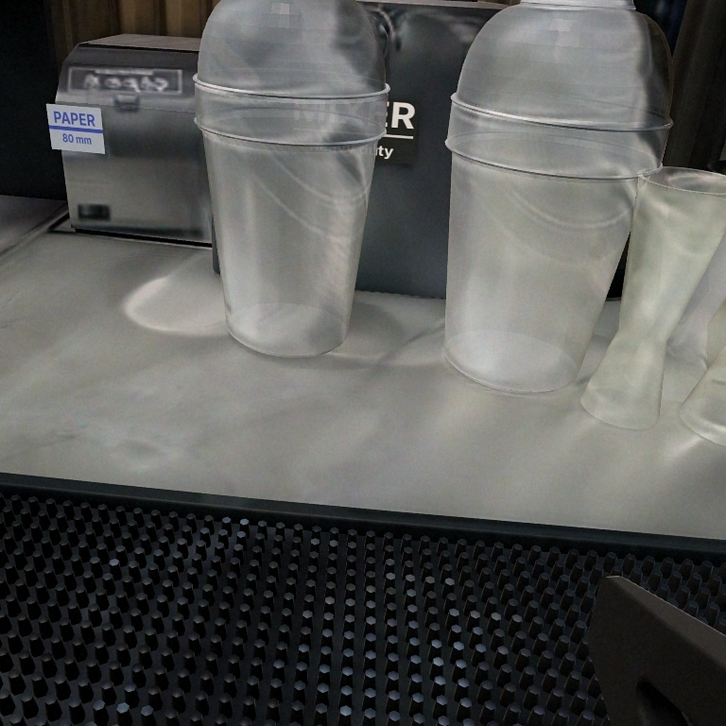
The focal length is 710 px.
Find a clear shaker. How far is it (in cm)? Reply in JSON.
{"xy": [275, 127], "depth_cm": 30.1}
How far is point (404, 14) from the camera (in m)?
0.389
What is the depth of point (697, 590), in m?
0.233
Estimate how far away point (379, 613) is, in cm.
22.0
